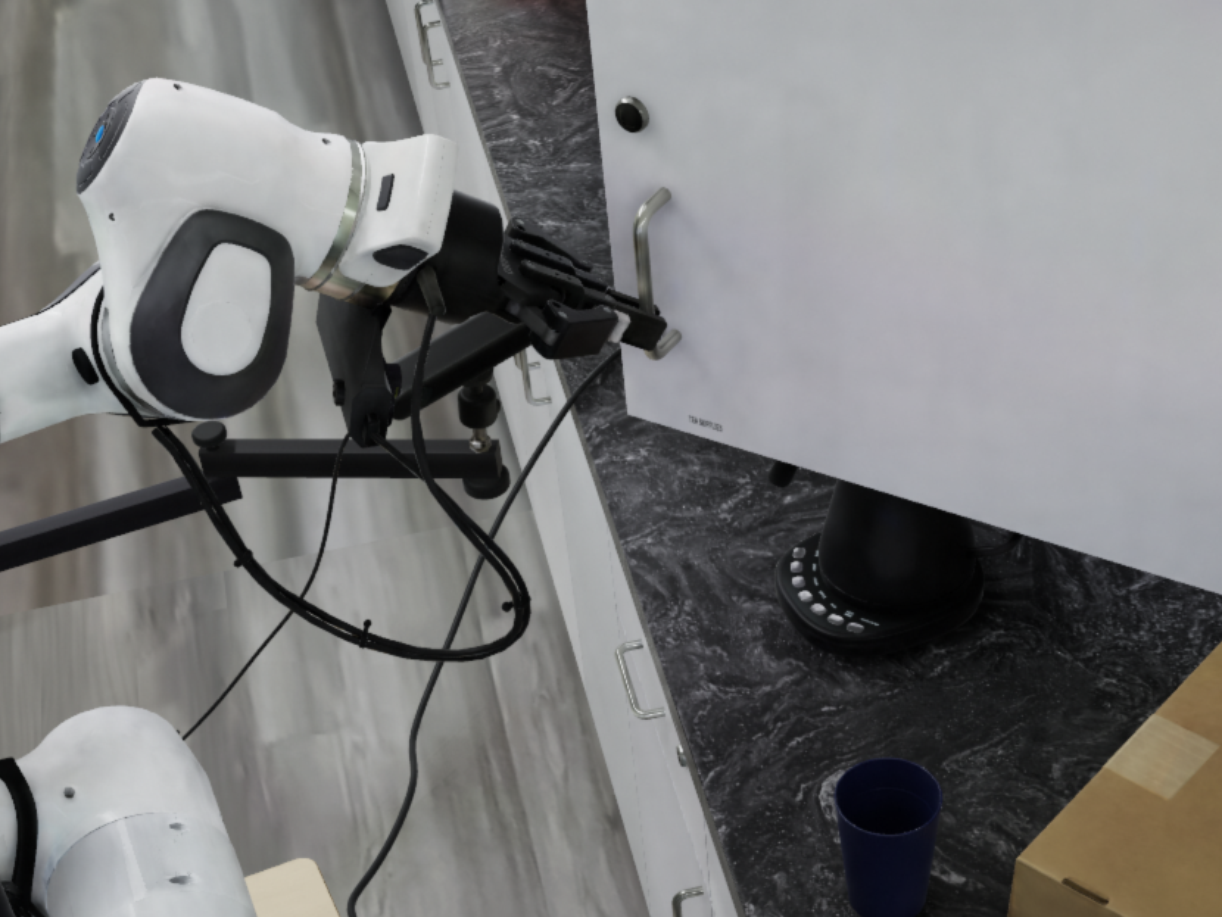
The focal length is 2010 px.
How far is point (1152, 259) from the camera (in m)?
1.05
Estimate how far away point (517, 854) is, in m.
2.83
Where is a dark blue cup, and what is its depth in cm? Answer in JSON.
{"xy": [873, 814], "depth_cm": 159.0}
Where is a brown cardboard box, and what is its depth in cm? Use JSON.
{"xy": [1177, 908], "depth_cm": 146.8}
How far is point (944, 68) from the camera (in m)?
1.05
